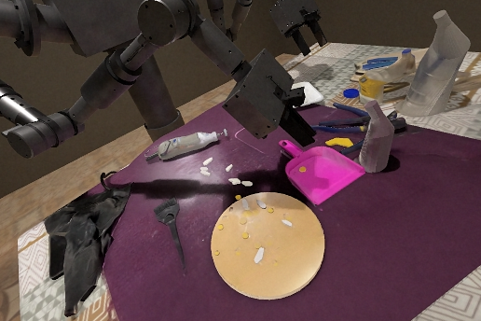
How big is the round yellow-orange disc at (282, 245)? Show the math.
Actual size ≈ 20.5 cm
Endpoints: (210, 245), (324, 245)
Apparent size = 324 - 210 = 114 px
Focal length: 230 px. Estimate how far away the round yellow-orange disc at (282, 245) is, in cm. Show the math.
Depth = focal length * actual size / apparent size = 230 * 20.5 / 114 = 41.4 cm
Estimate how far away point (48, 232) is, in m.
0.584
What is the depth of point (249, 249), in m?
0.421
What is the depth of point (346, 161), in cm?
51.7
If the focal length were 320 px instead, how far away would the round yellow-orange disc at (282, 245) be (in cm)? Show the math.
Depth = focal length * actual size / apparent size = 320 * 20.5 / 114 = 57.5 cm
